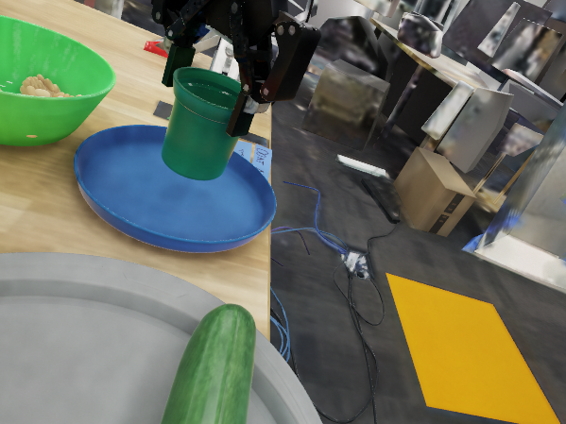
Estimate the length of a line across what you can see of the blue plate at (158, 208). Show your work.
Real size ≈ 18.2 cm
Edge pixels: (74, 155), (268, 225)
Apparent size = √((268 - 74)² + (225 - 155)²) = 206 px
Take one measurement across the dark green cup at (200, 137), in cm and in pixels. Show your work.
Real size ≈ 10.3 cm
Edge pixels: (194, 180), (211, 70)
Apparent size = √((211 - 194)² + (180 - 70)²) = 111 px
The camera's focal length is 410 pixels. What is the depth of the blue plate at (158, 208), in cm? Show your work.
Depth = focal length · real size / apparent size = 410 · 18.2 / 206 = 36.2 cm
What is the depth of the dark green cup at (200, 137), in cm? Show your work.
Depth = focal length · real size / apparent size = 410 · 10.3 / 111 = 38.0 cm
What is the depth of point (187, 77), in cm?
36.2
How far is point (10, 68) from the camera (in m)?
0.400
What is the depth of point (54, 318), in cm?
24.8
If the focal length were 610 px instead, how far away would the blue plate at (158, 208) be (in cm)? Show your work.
Depth = focal length · real size / apparent size = 610 · 18.2 / 206 = 53.9 cm
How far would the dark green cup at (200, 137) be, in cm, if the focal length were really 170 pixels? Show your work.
Depth = focal length · real size / apparent size = 170 · 10.3 / 111 = 15.8 cm
